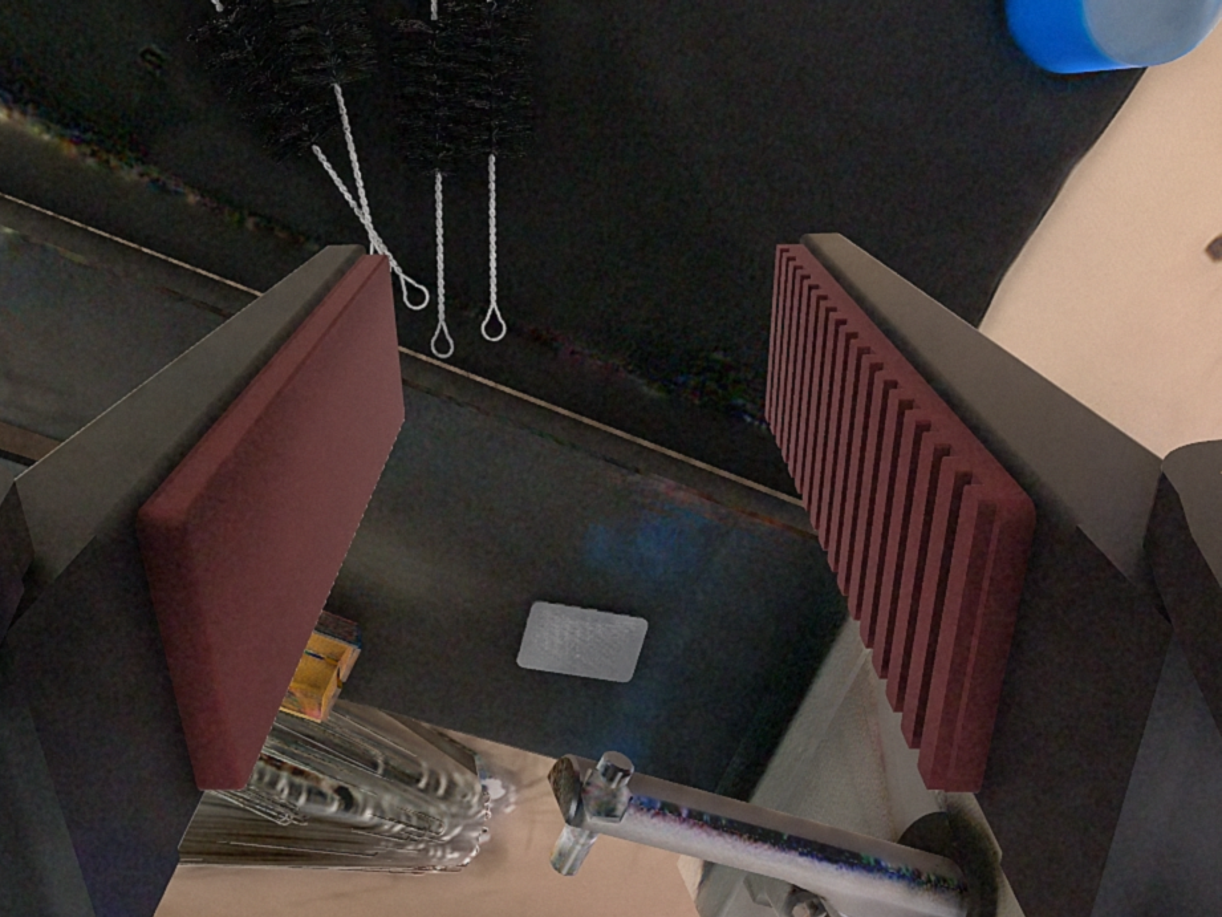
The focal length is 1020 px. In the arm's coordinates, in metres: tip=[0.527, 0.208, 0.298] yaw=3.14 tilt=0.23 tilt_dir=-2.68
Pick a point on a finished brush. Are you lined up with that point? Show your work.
Finished brush: at (333, 65)
Going straight down, the gripper lands at: (447, 215)
Offset right in the image: about -0.029 m
Offset up in the image: about 0.042 m
Image right, in the arm's axes = (cos(yaw), sin(yaw)) = (cos(3.14), sin(3.14)) = (-1.000, 0.002)
Image up, in the arm's axes = (-sin(yaw), cos(yaw)) = (-0.002, -1.000)
Move = offset right * image right + offset up * image up = -0.029 * (-1.000, 0.002) + 0.042 * (-0.002, -1.000) = (0.029, -0.042) m
New position = tip + move = (0.527, 0.208) + (0.029, -0.042) = (0.556, 0.166) m
Distance to move = sqrt(0.029^2 + (-0.042)^2) = 0.051 m
Lined up (within 0.02 m)? 0.051 >= 0.02, so no
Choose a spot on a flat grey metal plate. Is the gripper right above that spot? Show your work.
Flat grey metal plate: at (568, 645)
Going straight down, the gripper lands at: (447, 215)
Offset right in the image: about 0.026 m
Offset up in the image: about -0.128 m
Image right, in the arm's axes = (cos(yaw), sin(yaw)) = (cos(3.14), sin(3.14)) = (-1.000, 0.002)
Image up, in the arm's axes = (-sin(yaw), cos(yaw)) = (-0.002, -1.000)
Move = offset right * image right + offset up * image up = 0.026 * (-1.000, 0.002) + (-0.128) * (-0.002, -1.000) = (-0.026, 0.128) m
New position = tip + move = (0.527, 0.208) + (-0.026, 0.128) = (0.501, 0.336) m
Distance to move = sqrt((-0.026)^2 + 0.128^2) = 0.131 m
Lined up (within 0.02 m)? 0.131 >= 0.02, so no
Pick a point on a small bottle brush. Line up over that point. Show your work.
Small bottle brush: at (305, 134)
Going straight down, the gripper lands at: (447, 215)
Offset right in the image: about -0.039 m
Offset up in the image: about 0.024 m
Image right, in the arm's axes = (cos(yaw), sin(yaw)) = (cos(3.14), sin(3.14)) = (-1.000, 0.002)
Image up, in the arm's axes = (-sin(yaw), cos(yaw)) = (-0.002, -1.000)
Move = offset right * image right + offset up * image up = -0.039 * (-1.000, 0.002) + 0.024 * (-0.002, -1.000) = (0.039, -0.024) m
New position = tip + move = (0.527, 0.208) + (0.039, -0.024) = (0.566, 0.184) m
Distance to move = sqrt(0.039^2 + (-0.024)^2) = 0.046 m
Lined up before moving (within 0.02 m)? 0.046 >= 0.02, so no
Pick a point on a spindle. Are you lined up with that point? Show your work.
Spindle: at (902, 895)
Going straight down, the gripper lands at: (447, 215)
Offset right in the image: about 0.080 m
Offset up in the image: about -0.139 m
Image right, in the arm's axes = (cos(yaw), sin(yaw)) = (cos(3.14), sin(3.14)) = (-1.000, 0.002)
Image up, in the arm's axes = (-sin(yaw), cos(yaw)) = (-0.002, -1.000)
Move = offset right * image right + offset up * image up = 0.080 * (-1.000, 0.002) + (-0.139) * (-0.002, -1.000) = (-0.080, 0.139) m
New position = tip + move = (0.527, 0.208) + (-0.080, 0.139) = (0.447, 0.347) m
Distance to move = sqrt((-0.080)^2 + 0.139^2) = 0.160 m
Lined up (within 0.02 m)? 0.160 >= 0.02, so no
